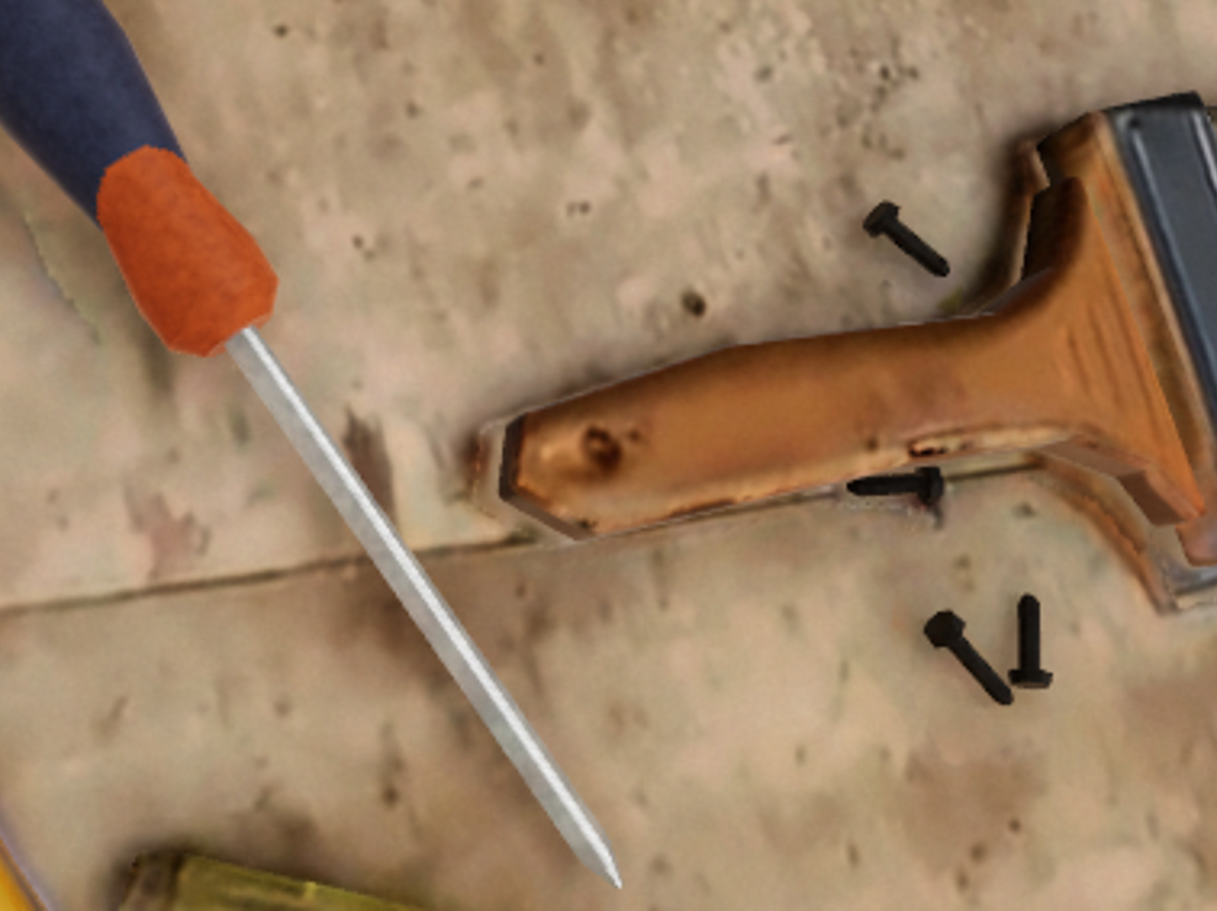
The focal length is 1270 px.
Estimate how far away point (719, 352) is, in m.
0.224
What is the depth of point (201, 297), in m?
0.211
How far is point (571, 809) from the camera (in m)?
0.217
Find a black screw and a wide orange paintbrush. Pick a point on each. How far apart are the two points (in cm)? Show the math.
Black screw: pixel (944, 632), depth ≈ 23.7 cm
Wide orange paintbrush: pixel (1160, 239), depth ≈ 24.6 cm
Difference across the image ≈ 8.7 cm
Depth difference = 24.6 - 23.7 = 0.9 cm
Total distance = √(difference across the image² + depth difference²) = √(8.7² + 0.9²) = 8.7 cm
